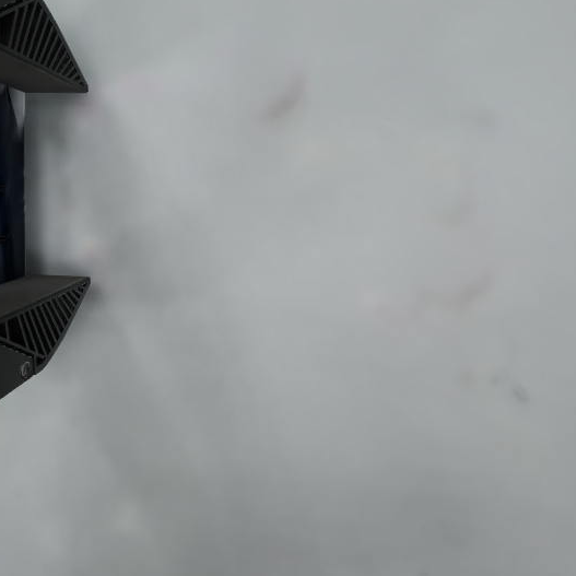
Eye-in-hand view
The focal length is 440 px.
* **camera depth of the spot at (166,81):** 16.2 cm
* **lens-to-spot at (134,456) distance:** 20.0 cm
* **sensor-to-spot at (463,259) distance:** 17.8 cm
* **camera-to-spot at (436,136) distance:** 16.7 cm
